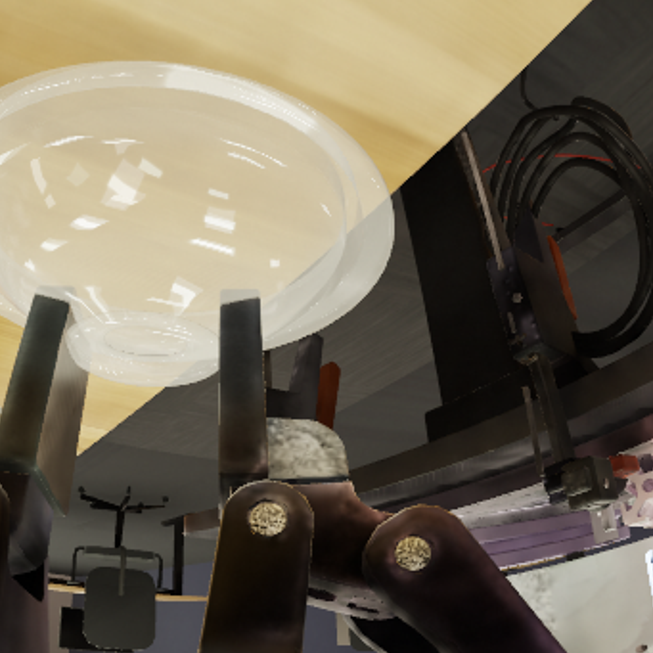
what's the real distance pixel 265,575 to the clear lid @ 150,196
Give it in centimetres. No need to be exact.
5 centimetres
Which of pixel 450,357 and the clear lid @ 150,196 is the camera farther from?
Pixel 450,357
What's the camera's distance to pixel 343,12? Give it in centimetres. No need to be exact.
12 centimetres
